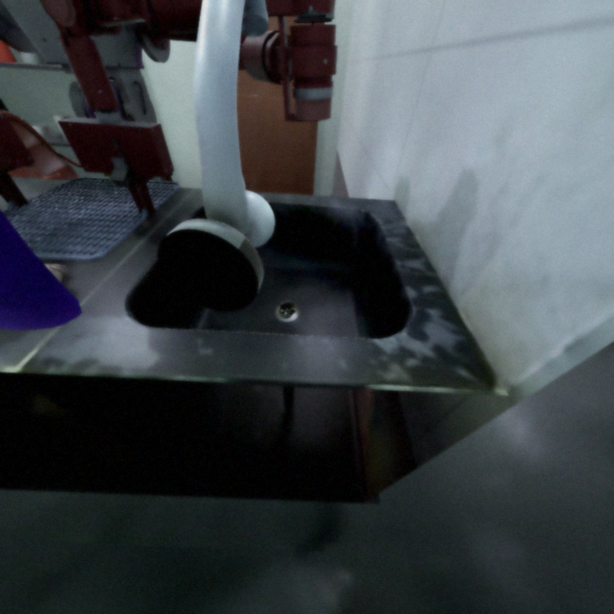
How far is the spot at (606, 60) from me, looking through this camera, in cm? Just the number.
20.8
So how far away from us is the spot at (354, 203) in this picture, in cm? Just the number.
67.7
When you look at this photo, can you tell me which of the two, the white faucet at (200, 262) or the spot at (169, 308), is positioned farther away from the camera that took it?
spot at (169, 308)
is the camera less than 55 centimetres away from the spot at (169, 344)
yes
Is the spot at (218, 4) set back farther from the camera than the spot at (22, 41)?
no
